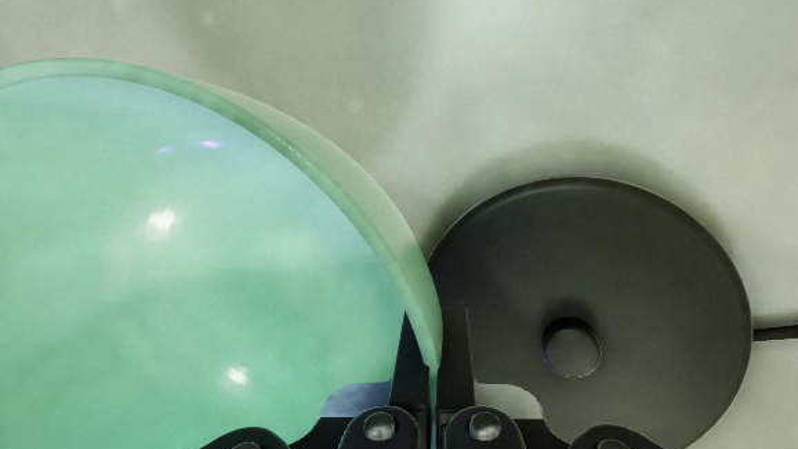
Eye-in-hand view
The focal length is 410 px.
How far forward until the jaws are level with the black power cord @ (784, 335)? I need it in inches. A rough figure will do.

3in

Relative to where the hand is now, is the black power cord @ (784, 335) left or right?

right

